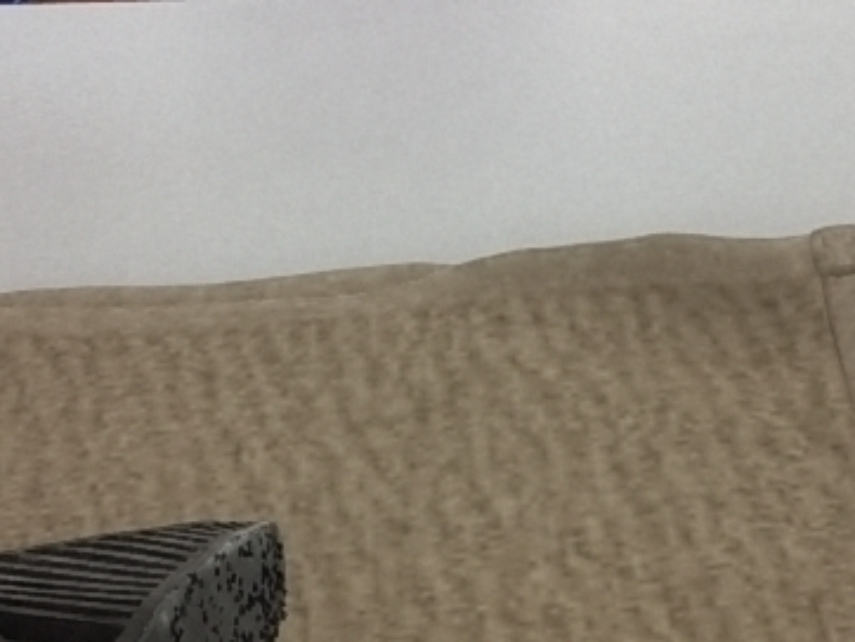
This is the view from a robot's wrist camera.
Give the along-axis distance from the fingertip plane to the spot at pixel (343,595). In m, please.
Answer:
0.117 metres
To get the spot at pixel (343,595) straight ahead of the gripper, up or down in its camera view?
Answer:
down
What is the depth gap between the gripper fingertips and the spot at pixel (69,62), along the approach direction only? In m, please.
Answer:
0.319 metres
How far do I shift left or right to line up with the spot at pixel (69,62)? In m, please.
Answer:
left 0.133 metres
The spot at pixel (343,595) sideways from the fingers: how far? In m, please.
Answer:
left 0.037 metres
